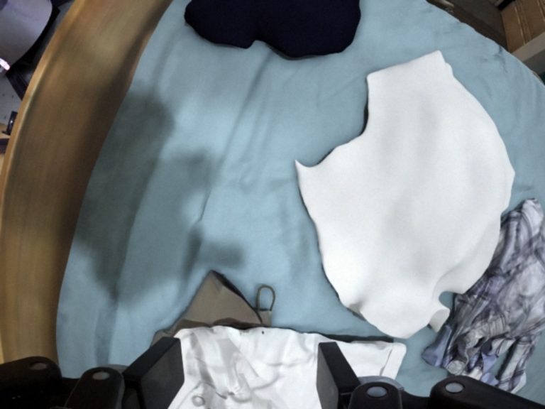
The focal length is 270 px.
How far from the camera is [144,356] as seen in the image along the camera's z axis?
0.07 meters

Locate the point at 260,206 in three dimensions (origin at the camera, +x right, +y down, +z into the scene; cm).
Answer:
(-1.6, 0.3, 35.2)

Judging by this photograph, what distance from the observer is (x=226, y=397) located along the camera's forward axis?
0.28 metres

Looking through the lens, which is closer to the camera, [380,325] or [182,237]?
[380,325]

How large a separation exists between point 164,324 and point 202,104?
0.32 metres

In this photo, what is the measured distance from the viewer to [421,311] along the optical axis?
288mm

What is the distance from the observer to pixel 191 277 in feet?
1.15

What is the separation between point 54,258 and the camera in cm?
27.8

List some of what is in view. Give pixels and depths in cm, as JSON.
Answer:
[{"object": "white clothing", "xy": [374, 204], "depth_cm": 31.7}]

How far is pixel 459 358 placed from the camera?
32.6 cm

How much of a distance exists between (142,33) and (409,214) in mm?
453

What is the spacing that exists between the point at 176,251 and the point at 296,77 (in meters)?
0.29

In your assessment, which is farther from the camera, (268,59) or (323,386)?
(268,59)

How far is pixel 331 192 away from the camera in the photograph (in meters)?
0.33

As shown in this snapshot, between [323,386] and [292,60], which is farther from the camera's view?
[292,60]

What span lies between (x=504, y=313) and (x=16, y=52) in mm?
914

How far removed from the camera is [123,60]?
30.2 cm

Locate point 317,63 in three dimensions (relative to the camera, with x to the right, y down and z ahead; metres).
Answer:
(0.064, -0.201, 0.343)
